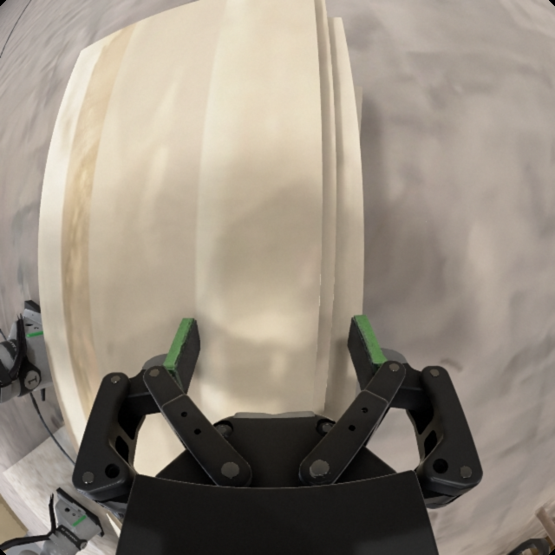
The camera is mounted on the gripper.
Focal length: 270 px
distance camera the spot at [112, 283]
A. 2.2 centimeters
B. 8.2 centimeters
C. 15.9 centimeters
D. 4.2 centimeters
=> C.
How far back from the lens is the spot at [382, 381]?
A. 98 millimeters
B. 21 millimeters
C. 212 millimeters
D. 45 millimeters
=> A.
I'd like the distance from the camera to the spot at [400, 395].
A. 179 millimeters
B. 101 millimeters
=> B.
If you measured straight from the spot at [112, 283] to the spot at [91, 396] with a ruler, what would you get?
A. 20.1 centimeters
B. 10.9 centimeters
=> B.
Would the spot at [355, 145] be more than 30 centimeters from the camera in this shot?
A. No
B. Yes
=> A.
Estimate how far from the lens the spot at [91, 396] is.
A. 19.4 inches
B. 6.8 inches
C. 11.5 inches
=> B.
